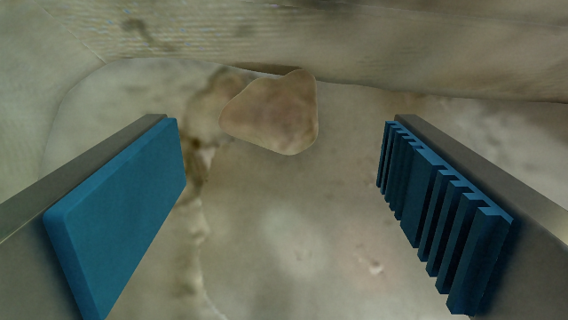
Q: Where along the depth axis is point column 289, row 68, counting from the camera? Use centimetres.
A: 14.4 cm
Q: In the actual world, point column 555, row 88 is how far from point column 548, row 98? Use centimetres.
A: 0.9 cm
Q: How far away does point column 548, row 98 sit from the point where this was shot? Use centimetres.
A: 14.0 cm
Q: depth from camera for point column 330, row 172
Use centimetres.
A: 15.1 cm
Q: How far into the scene is point column 25, row 59, counting from the camera? Use centimetres.
A: 12.4 cm
